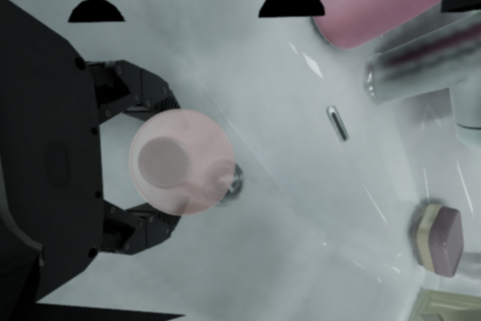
1. Not the length, the width: how wide is the pink cup?
8.0 centimetres
2. If I drew a straight line from the pink cup near 178,178 to the rounded rectangular block near 427,212, how long would it be?
34.7 centimetres
3. Please tell me the depth of the rounded rectangular block as seen from the camera.
25.4 centimetres
4. the depth at the pink cup?
22.1 centimetres
